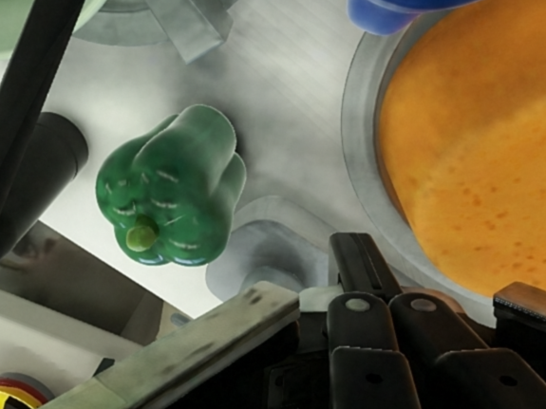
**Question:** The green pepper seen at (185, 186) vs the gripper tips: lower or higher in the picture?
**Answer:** Higher.

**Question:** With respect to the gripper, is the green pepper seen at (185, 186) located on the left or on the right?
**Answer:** Left.

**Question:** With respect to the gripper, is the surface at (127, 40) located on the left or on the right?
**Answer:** Left.

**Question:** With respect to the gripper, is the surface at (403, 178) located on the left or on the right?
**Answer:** Right.

